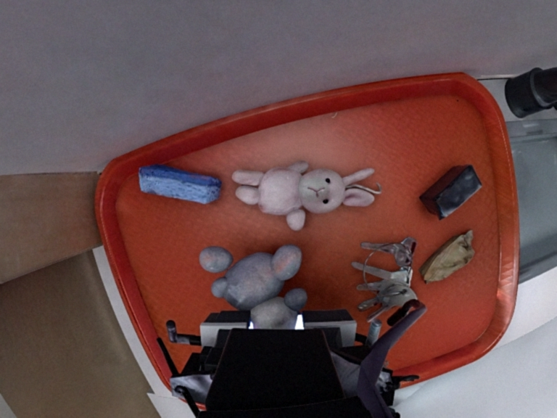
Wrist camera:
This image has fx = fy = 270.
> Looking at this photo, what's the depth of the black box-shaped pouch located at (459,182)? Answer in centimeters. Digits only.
17.2
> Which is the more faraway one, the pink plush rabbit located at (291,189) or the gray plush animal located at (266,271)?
pink plush rabbit
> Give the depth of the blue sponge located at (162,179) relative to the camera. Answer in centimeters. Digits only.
20.4
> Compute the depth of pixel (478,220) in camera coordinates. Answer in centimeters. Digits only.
20.9
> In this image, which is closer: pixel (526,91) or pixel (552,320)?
pixel (526,91)
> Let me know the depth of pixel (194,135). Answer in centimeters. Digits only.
21.1
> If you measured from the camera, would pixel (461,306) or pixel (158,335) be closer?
pixel (461,306)
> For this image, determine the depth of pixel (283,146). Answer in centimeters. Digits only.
21.9
